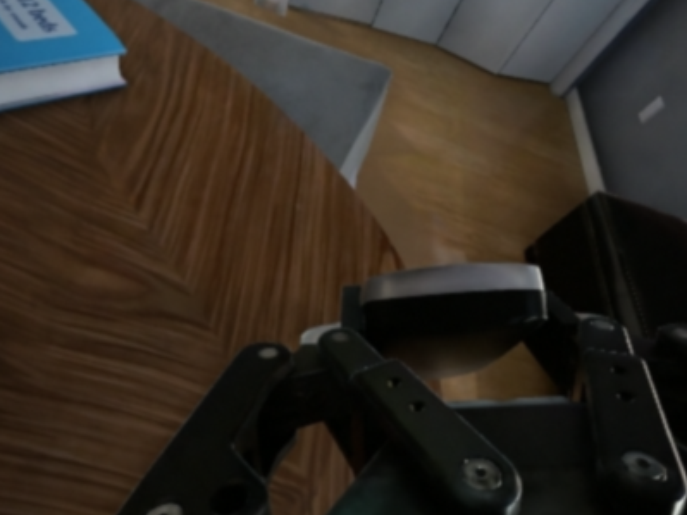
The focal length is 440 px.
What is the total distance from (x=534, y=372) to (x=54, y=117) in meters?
1.608

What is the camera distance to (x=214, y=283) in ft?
1.031

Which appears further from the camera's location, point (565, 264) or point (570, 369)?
point (565, 264)

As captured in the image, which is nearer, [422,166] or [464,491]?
[464,491]

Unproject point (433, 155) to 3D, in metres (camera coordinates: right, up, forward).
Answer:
(0.409, 0.458, 1.935)

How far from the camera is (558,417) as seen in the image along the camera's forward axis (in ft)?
0.284

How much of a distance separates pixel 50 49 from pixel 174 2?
3.168 feet

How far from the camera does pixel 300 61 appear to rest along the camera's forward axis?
1.140 metres

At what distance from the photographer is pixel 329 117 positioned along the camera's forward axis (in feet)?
3.704

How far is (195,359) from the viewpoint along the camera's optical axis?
284mm

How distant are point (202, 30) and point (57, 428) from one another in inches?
43.49

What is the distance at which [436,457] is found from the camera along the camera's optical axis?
0.232 feet

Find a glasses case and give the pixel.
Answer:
(438, 336)

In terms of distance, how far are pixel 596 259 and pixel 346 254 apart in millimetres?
1331

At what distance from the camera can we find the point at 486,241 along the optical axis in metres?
1.787

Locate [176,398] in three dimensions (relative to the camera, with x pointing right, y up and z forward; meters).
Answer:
(-0.099, -0.084, 0.269)

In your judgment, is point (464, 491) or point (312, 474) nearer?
point (464, 491)

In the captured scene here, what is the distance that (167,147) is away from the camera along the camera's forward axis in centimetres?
35.9
